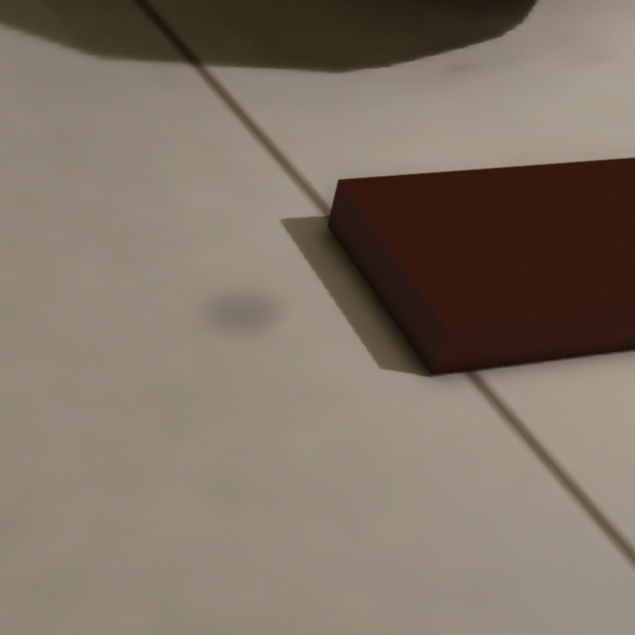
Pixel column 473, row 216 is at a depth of 50.3 centimetres.
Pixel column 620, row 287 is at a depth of 49.2 centimetres.
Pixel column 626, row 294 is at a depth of 49.1 centimetres.
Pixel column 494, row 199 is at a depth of 51.1 centimetres.
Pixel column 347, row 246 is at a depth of 50.6 centimetres.
